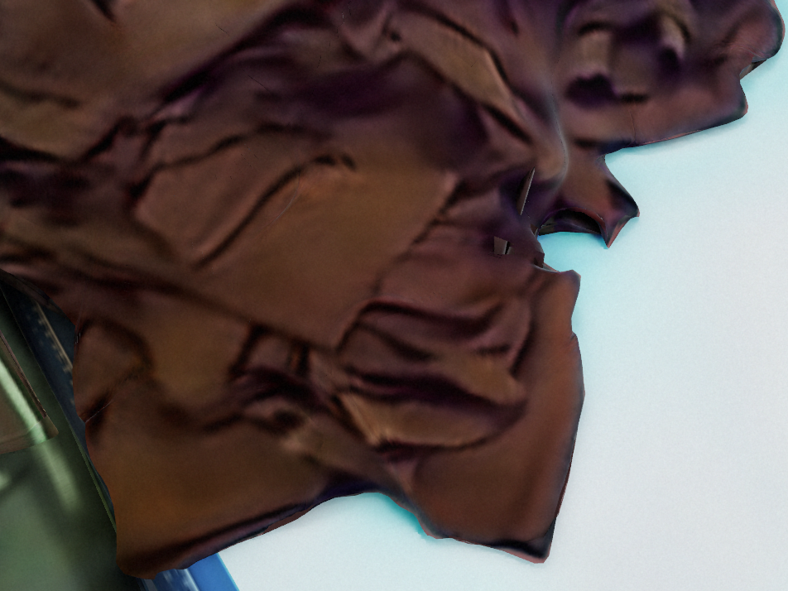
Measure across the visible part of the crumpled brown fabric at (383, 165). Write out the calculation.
True size ≈ 13.8 cm
Edge pixels: (212, 271), (505, 91)
Size in pixels = sqrt((505 - 212)^2 + (271 - 91)^2) = 344 px
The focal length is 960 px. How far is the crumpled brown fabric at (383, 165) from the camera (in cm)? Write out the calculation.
Depth = focal length * true size / size in pixels = 960 * 13.8 / 344 = 38.5 cm
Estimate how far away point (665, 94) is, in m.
0.464
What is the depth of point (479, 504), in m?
0.347
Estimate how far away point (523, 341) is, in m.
0.370
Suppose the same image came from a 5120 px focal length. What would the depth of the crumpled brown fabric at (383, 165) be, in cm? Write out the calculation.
Depth = focal length * true size / size in pixels = 5120 * 13.8 / 344 = 205.4 cm
